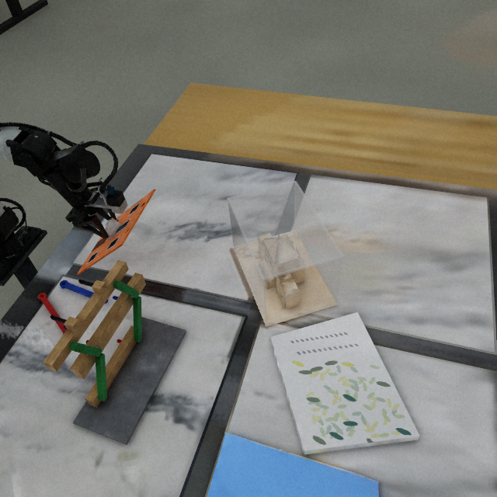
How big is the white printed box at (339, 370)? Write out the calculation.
Real size: about 28.1 cm
Endpoints: (325, 321), (362, 447)
Apparent size = sqrt((362 - 325)^2 + (447 - 321)^2) = 131 px
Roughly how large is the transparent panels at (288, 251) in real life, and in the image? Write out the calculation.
Real size: about 32.8 cm
Endpoints: (268, 187), (307, 312)
Apparent size = sqrt((307 - 268)^2 + (312 - 187)^2) = 131 px
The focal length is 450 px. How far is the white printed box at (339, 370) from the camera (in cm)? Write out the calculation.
Depth = focal length * real size / apparent size = 450 * 28.1 / 131 = 96.5 cm
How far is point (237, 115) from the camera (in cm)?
180.8
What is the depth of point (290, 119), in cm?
176.0
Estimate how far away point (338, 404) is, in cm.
91.3
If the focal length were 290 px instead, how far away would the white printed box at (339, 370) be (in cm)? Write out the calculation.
Depth = focal length * real size / apparent size = 290 * 28.1 / 131 = 62.2 cm
